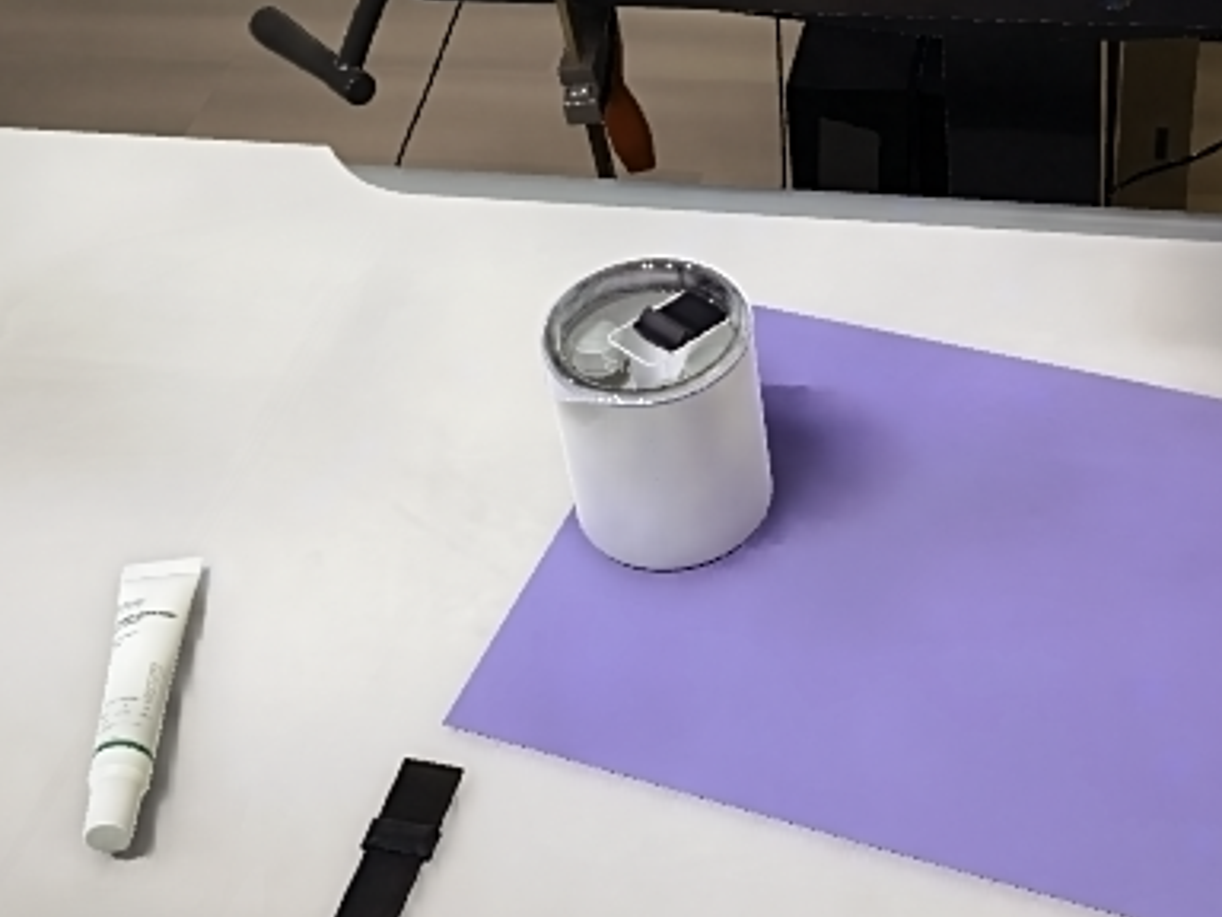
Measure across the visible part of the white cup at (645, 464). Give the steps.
Real span ~ 8.2 cm
Edge pixels: (569, 481), (766, 439)
Span in pixels = sqrt((766 - 569)**2 + (481 - 439)**2) = 201 px
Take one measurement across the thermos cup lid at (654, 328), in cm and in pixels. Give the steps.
Real span ~ 8.4 cm
Edge pixels: (541, 347), (750, 312)
Span in pixels = sqrt((750 - 541)**2 + (347 - 312)**2) = 212 px
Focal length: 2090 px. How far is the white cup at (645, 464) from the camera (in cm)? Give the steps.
Depth = focal length * real span / span in pixels = 2090 * 8.2 / 201 = 85.3 cm
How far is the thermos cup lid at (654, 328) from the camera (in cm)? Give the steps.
Depth = focal length * real span / span in pixels = 2090 * 8.4 / 212 = 82.8 cm
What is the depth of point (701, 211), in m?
1.05
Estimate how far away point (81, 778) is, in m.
0.82
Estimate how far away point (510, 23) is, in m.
2.49
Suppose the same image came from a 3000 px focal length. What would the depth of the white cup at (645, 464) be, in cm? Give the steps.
Depth = focal length * real span / span in pixels = 3000 * 8.2 / 201 = 122.4 cm
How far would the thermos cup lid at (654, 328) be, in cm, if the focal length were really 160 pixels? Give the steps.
Depth = focal length * real span / span in pixels = 160 * 8.4 / 212 = 6.3 cm
